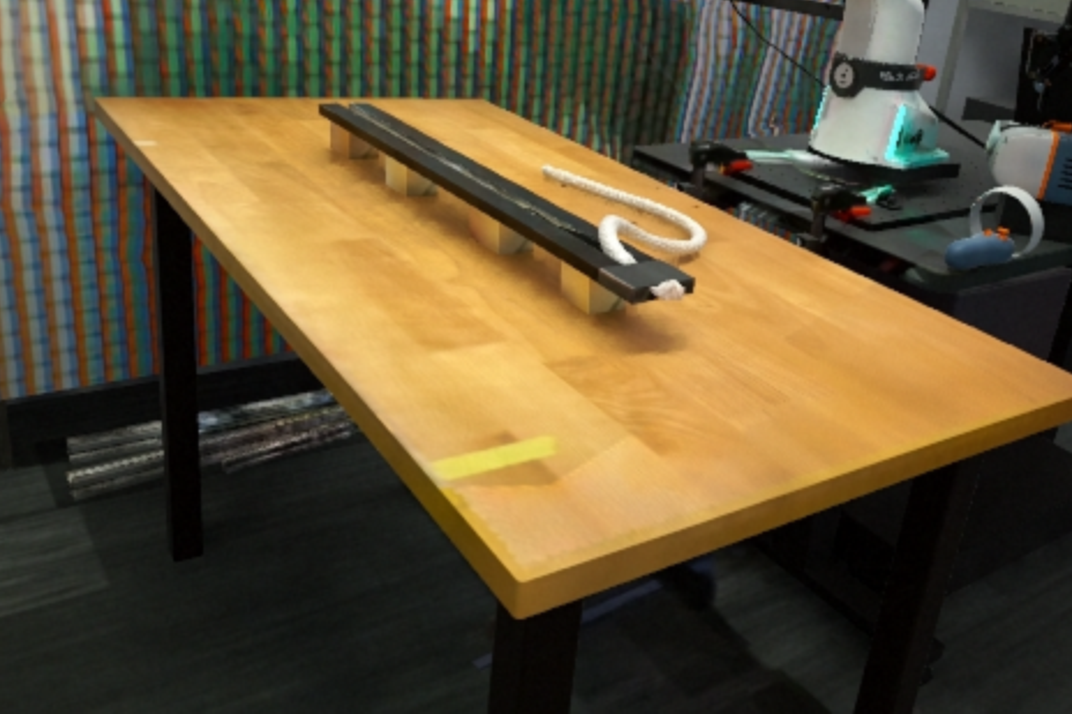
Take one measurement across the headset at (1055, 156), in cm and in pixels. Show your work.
Real size ~ 11.2 cm
Edge pixels: (1041, 200), (1067, 122)
Size in pixels = sqrt((1067 - 1041)**2 + (200 - 122)**2) = 82 px
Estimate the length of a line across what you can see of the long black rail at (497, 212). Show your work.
Real size ~ 7.7 cm
Edge pixels: (481, 244), (514, 182)
Size in pixels = sqrt((514 - 481)**2 + (244 - 182)**2) = 70 px
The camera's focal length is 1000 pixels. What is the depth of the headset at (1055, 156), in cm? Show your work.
Depth = focal length * real size / size in pixels = 1000 * 11.2 / 82 = 136.6 cm
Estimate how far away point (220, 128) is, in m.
1.33
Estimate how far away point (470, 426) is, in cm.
68.6
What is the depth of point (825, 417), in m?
0.77
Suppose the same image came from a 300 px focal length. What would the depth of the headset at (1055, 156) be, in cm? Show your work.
Depth = focal length * real size / size in pixels = 300 * 11.2 / 82 = 41.0 cm
